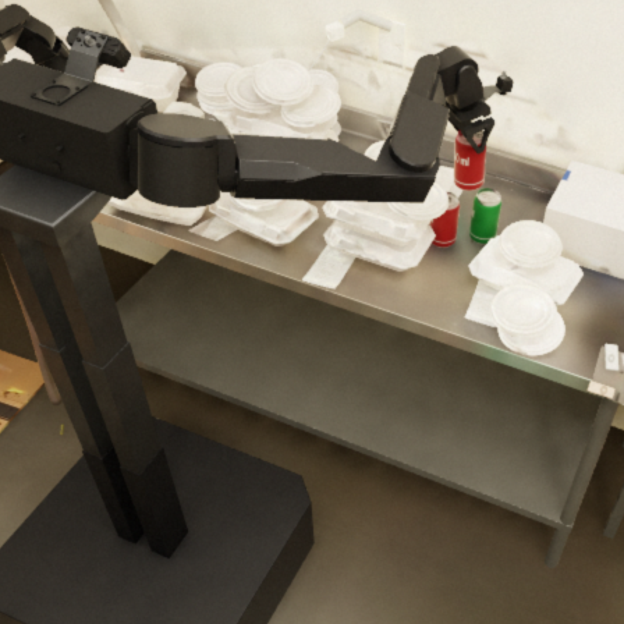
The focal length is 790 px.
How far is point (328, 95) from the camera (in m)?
1.821
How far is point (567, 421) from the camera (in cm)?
229.6
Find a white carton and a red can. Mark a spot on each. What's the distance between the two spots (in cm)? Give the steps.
White carton: pixel (591, 197), depth ≈ 183.4 cm
Red can: pixel (468, 177), depth ≈ 166.0 cm
Gap in the image plane ≈ 29.1 cm
Depth gap = 183.4 - 166.0 = 17.4 cm
Distance = sqrt(gap in the image plane^2 + depth gap^2) = sqrt(29.1^2 + 17.4^2) = 33.9 cm
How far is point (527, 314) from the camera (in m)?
1.629
